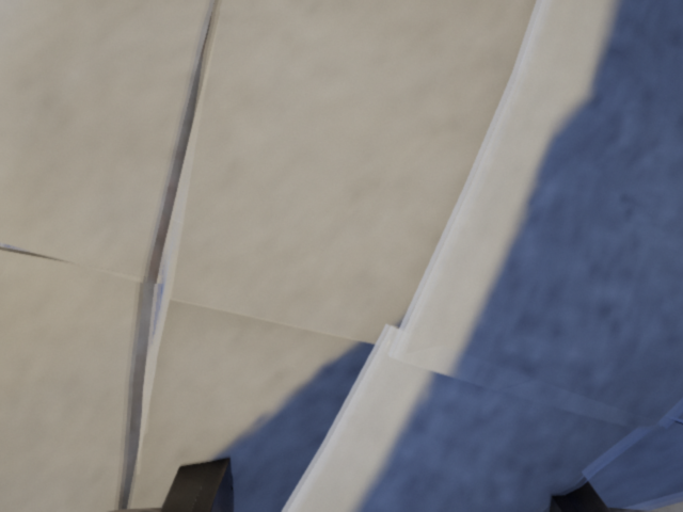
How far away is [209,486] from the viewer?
13.6 cm

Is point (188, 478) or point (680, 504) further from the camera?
point (680, 504)

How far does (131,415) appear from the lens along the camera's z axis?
13.8cm

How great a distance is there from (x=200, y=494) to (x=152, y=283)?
30 mm

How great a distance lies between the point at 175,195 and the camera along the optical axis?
0.427 feet

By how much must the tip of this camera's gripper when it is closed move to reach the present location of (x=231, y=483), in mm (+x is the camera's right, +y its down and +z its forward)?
(-22, -5, -21)

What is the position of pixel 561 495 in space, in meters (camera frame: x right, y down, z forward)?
(0.031, 0.034, 0.136)

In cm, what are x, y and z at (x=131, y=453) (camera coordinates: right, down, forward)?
(-3.1, 2.9, 14.1)

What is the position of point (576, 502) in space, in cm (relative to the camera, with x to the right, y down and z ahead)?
(3.3, 3.4, 13.3)

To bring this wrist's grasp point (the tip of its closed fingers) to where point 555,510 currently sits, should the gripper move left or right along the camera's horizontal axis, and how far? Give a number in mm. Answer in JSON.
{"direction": "right", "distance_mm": 24}

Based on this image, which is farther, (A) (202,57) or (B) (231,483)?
(B) (231,483)

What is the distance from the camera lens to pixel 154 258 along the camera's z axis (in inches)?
5.14

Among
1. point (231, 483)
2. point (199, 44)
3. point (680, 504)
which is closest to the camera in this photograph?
point (199, 44)

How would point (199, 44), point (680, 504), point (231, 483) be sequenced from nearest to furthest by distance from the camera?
point (199, 44) < point (231, 483) < point (680, 504)

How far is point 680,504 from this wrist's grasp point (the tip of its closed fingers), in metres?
0.06

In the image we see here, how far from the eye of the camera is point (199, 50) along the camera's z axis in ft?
0.41

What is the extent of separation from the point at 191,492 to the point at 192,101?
2.14 inches

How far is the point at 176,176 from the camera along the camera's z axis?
129mm

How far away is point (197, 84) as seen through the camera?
12.6 centimetres

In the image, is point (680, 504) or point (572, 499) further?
point (680, 504)

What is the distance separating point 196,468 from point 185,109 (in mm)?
55

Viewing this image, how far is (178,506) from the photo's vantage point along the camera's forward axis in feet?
0.42

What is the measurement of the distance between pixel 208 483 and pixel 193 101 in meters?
0.05

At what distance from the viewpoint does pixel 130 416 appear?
0.14 m

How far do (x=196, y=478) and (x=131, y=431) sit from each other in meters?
0.01
